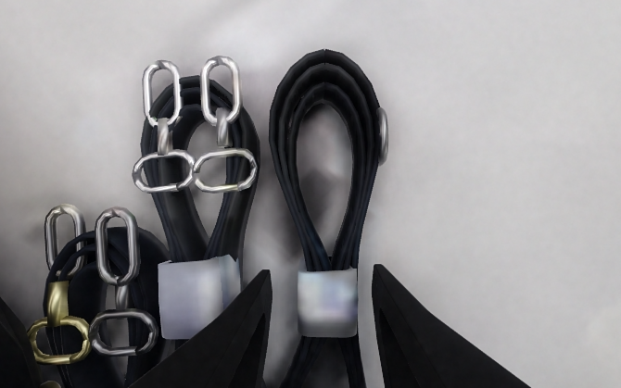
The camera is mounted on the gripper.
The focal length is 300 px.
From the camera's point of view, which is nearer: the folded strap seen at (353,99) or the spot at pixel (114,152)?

folded strap seen at (353,99)

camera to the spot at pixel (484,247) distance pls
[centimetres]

13.2

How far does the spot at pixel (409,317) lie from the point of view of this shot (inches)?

2.8

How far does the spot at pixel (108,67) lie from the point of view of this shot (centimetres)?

13.7

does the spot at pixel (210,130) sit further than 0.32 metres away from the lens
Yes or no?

No.

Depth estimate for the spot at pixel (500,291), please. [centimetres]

13.3

